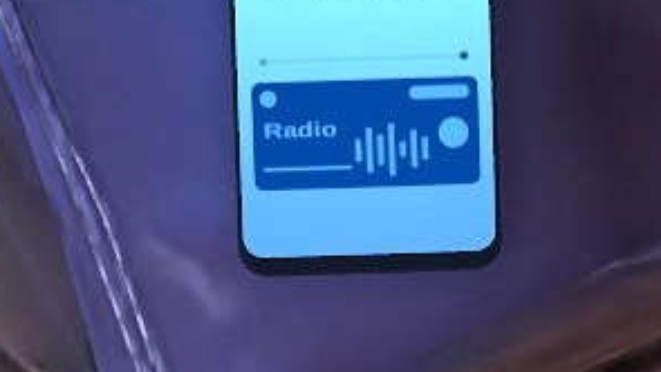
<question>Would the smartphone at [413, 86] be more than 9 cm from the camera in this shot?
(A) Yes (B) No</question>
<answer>A</answer>
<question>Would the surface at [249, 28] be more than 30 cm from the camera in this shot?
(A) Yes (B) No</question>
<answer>B</answer>
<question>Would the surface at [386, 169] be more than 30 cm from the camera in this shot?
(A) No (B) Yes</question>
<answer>A</answer>
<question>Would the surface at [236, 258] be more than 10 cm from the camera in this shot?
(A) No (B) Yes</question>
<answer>B</answer>
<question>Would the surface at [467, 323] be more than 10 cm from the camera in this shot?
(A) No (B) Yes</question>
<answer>B</answer>
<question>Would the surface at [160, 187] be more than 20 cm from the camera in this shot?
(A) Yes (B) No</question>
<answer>A</answer>
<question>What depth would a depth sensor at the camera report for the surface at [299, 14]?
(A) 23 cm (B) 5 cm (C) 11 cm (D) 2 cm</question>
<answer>A</answer>
